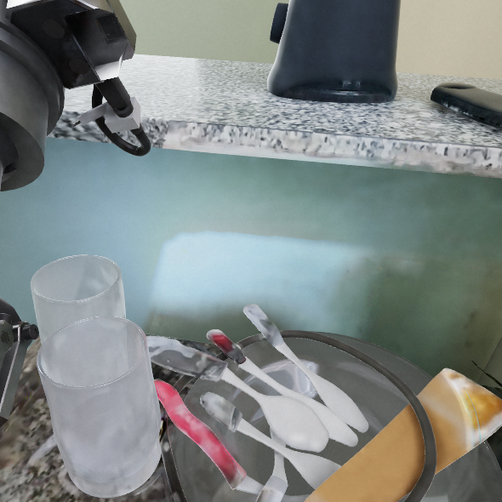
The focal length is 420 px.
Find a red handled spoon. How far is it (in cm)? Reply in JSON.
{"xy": [225, 465], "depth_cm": 29.1}
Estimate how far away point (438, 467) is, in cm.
28.6
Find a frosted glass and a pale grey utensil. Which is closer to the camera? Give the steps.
Frosted glass: pixel (92, 414), depth ≈ 24.9 cm
Pale grey utensil: pixel (340, 402), depth ≈ 36.0 cm
Depths: 24.9 < 36.0
Answer: frosted glass
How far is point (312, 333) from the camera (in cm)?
39.0
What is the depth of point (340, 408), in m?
0.36
